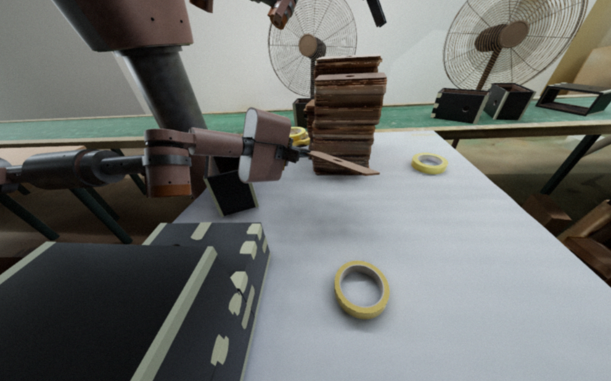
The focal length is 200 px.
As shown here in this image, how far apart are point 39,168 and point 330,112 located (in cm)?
58.0

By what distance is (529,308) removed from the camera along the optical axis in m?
0.331

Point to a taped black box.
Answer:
[226,375]

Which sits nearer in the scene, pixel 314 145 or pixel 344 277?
pixel 344 277

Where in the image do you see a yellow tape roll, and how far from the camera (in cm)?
(348, 306), 33.5 cm

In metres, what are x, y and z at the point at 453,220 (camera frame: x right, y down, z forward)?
(0.376, 0.077, 0.494)

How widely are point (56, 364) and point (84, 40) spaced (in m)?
0.773

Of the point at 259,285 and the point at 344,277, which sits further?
the point at 344,277

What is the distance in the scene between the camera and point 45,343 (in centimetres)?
15.7

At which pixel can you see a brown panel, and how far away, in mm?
[348,164], 468 mm

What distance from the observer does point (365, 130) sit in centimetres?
60.0

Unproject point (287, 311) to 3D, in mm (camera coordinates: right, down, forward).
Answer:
(-32, 219, 361)

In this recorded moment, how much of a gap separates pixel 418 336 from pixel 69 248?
0.486 metres

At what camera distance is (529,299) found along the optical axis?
0.342 metres

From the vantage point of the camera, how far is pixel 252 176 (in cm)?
39.9

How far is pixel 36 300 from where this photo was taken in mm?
185

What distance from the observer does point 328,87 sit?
54.9 centimetres

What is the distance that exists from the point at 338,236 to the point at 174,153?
0.373 m

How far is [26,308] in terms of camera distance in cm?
18.0

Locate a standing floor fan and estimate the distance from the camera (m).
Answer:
[317, 24], 1.369 m

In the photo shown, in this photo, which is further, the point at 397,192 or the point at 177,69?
the point at 177,69
